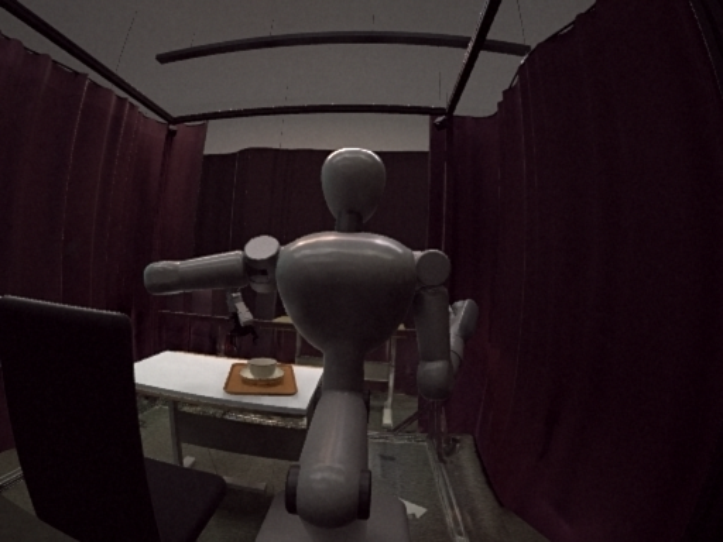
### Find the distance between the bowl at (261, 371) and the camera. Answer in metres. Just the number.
1.32

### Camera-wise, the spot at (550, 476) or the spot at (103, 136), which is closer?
spot at (550, 476)

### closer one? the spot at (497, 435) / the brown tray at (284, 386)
brown tray at (284, 386)

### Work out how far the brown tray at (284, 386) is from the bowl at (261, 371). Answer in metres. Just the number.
0.10

